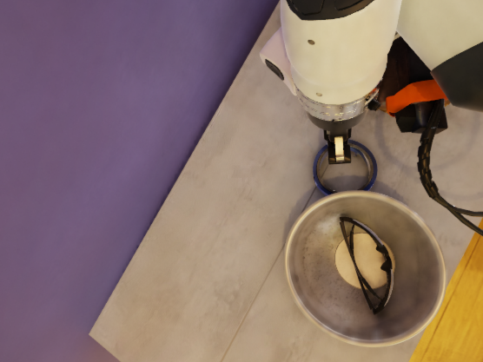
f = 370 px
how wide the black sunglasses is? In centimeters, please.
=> 5.1 cm
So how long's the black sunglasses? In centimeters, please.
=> 11.2 cm
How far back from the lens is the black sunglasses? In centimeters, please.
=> 50.4 cm
